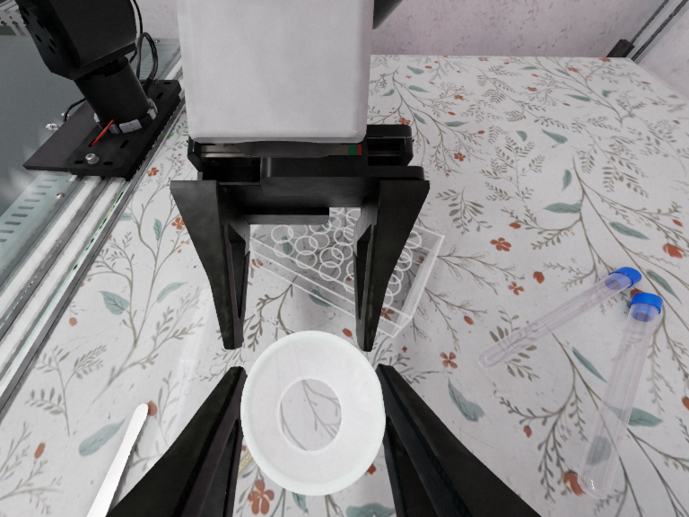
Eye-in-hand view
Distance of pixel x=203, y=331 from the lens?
Somewhere near 197 millimeters.
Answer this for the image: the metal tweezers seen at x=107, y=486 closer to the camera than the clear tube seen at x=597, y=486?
Yes.
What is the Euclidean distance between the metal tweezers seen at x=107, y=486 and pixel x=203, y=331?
roughly 102 millimeters
